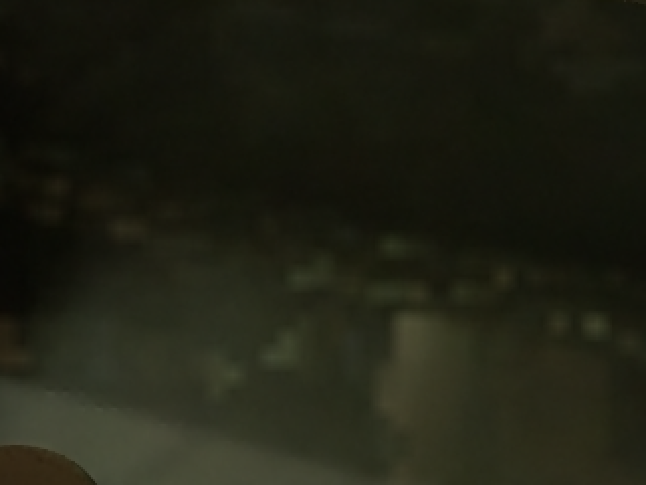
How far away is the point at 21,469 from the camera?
2.288ft

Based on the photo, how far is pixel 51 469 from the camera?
694 millimetres

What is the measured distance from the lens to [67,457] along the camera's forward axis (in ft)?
2.29

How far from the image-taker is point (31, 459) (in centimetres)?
69.9
